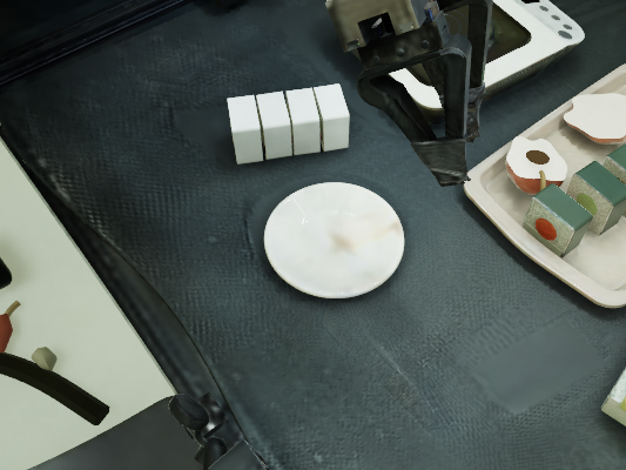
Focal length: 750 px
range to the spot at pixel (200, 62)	66.3cm.
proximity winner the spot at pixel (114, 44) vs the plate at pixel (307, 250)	The plate at pixel (307, 250).
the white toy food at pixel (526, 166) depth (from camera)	55.3cm.
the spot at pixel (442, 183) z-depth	39.2cm.
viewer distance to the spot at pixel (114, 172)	59.2cm.
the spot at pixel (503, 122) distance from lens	61.5cm.
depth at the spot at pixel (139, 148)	60.6cm.
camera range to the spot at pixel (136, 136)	61.3cm.
